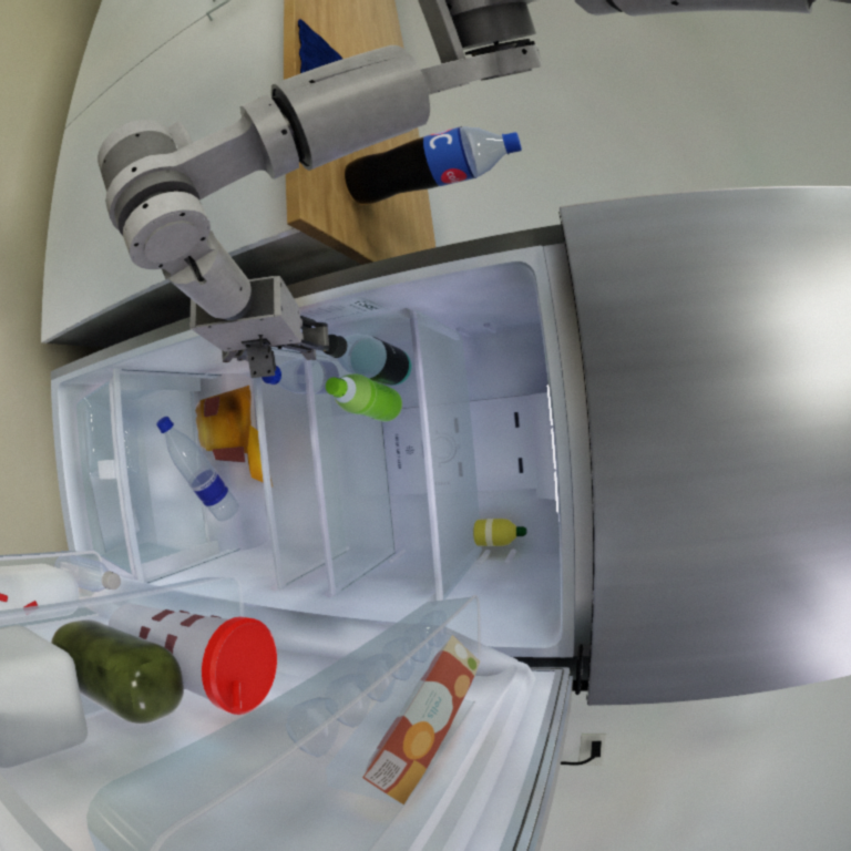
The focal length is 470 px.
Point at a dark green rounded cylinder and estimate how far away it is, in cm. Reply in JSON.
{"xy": [143, 678], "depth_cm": 32.4}
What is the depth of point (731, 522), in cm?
37.3
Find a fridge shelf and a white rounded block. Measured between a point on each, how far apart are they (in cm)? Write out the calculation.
Fridge shelf: at (439, 338), depth ≈ 81.0 cm
White rounded block: at (19, 715), depth ≈ 24.5 cm
Gap across the image ≈ 54.0 cm
Depth gap = 81.0 - 24.5 = 56.5 cm
Distance = sqrt(gap across the image^2 + depth gap^2) = sqrt(54.0^2 + 56.5^2) = 78.2 cm
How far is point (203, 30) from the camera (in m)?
0.69
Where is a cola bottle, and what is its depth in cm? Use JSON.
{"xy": [377, 178], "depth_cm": 66.1}
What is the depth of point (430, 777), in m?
0.31
